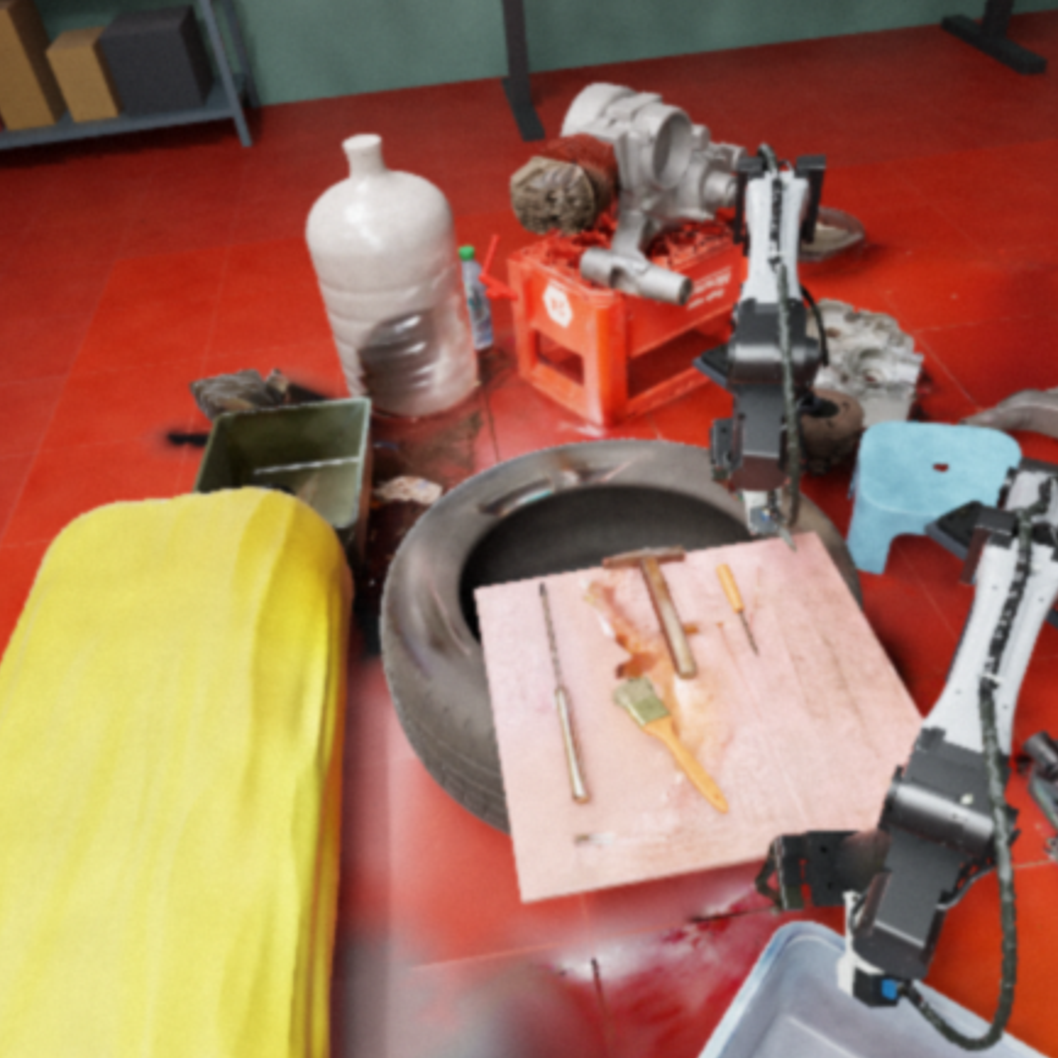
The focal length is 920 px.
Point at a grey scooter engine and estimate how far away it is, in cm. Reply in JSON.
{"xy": [577, 191], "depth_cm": 147.3}
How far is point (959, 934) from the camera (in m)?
1.03
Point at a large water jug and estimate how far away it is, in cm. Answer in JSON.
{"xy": [362, 274], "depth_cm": 158.7}
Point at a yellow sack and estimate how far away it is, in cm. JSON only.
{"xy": [196, 668], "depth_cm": 102.1}
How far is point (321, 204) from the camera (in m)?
1.59
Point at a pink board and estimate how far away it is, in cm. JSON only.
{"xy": [846, 704], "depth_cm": 97.6}
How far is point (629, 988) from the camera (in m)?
1.01
